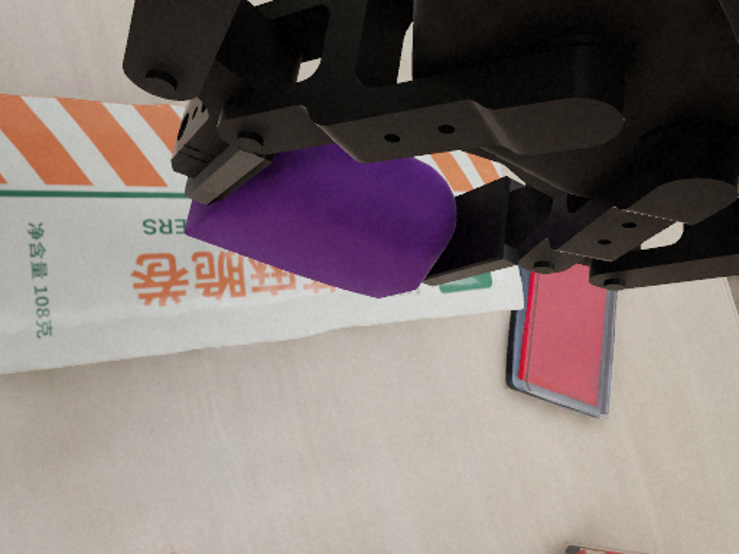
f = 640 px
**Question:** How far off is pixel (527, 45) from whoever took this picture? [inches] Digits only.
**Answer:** 3.2

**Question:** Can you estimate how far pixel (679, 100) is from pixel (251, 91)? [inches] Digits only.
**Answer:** 2.6

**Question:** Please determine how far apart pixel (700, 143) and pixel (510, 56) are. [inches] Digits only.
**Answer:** 1.2

